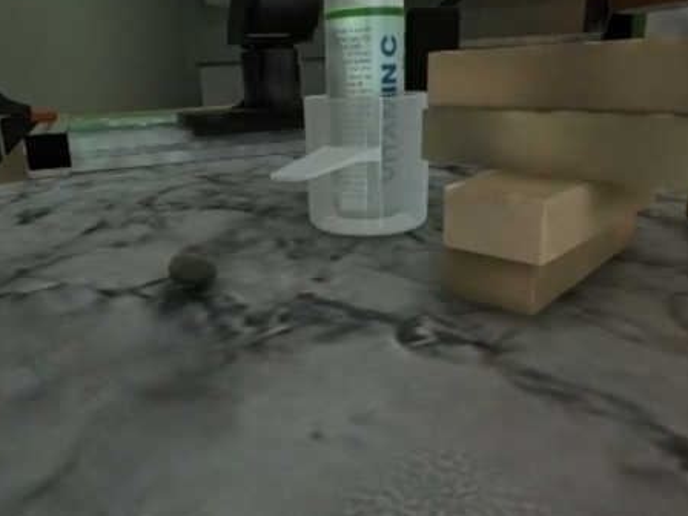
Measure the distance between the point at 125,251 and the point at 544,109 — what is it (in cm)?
14.1

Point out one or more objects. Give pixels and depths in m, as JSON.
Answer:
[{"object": "wooden block", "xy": [592, 74], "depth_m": 0.131}, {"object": "translucent plastic scoop", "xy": [358, 171], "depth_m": 0.196}, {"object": "small white cylinder", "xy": [363, 39], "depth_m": 0.195}]

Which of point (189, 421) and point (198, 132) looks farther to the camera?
point (198, 132)

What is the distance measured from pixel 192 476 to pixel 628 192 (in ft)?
0.431

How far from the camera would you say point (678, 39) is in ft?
0.386

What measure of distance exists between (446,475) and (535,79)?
0.321 feet

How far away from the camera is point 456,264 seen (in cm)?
14.8

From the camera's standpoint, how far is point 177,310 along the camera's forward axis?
0.481 ft

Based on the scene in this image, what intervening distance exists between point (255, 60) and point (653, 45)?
1.657 ft

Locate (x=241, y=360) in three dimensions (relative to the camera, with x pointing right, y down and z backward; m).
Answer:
(-0.022, 0.022, -0.121)

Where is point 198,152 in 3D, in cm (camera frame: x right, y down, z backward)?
(-15.3, -11.1, -59.5)

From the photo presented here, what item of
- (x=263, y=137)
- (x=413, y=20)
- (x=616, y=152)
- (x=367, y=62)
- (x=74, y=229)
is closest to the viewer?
(x=616, y=152)

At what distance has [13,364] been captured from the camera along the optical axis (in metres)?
0.120

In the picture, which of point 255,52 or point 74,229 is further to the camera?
point 255,52

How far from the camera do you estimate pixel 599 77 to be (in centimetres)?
13.0

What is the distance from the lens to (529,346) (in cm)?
12.6

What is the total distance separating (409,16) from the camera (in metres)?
0.698

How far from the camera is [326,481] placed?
0.280ft
